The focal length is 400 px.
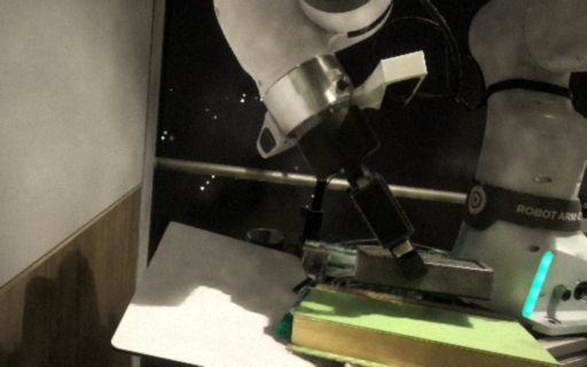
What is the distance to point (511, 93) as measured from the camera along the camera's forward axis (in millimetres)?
459

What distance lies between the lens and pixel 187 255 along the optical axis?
0.480 m

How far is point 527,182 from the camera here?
0.435 m

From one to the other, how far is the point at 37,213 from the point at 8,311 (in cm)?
12.1

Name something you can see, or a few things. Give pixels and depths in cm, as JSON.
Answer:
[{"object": "dark grey duster", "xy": [452, 281], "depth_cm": 36.8}]

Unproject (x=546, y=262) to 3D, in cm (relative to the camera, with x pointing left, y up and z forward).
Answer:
(-27.2, -8.4, 42.6)

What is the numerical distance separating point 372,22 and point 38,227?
48.6cm

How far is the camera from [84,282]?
2.331 feet

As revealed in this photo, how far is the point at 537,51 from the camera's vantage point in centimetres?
43.5

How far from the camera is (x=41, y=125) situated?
1.649 feet

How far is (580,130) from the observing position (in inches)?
16.64

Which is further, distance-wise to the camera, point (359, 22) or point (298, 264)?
point (298, 264)

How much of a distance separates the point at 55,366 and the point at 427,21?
0.773 meters

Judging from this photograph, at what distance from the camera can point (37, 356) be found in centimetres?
56.2

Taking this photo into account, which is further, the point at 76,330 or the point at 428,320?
the point at 76,330

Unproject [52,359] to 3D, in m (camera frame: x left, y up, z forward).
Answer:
(0.373, -0.272, 0.613)

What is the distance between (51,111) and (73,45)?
4.40 inches

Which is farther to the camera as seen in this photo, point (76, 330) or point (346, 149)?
point (76, 330)
